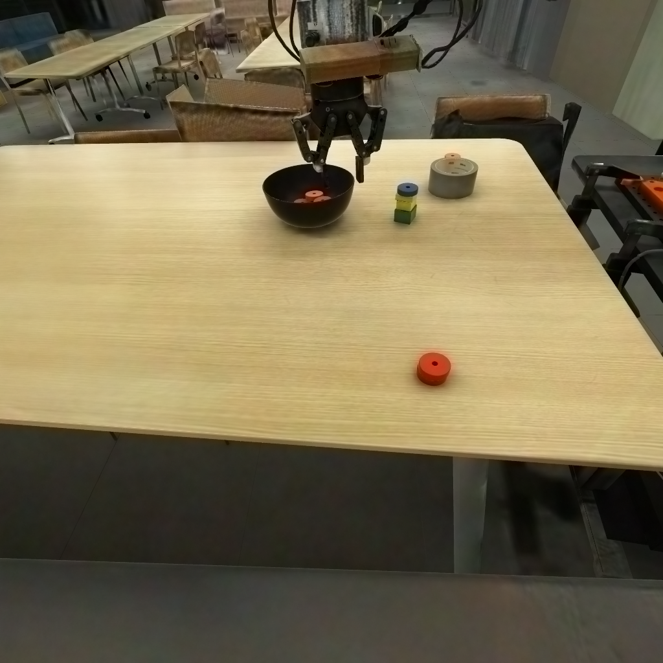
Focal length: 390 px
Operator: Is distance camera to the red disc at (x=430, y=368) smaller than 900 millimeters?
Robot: Yes.
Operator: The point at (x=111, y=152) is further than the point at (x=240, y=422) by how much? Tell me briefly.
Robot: The gap is 648 millimeters.
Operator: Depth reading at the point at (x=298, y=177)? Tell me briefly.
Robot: Roughly 789 millimeters.
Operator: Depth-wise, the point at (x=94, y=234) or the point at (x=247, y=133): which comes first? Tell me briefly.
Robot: The point at (x=94, y=234) is nearer.
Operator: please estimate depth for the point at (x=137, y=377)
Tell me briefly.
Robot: Looks like 487 millimeters.
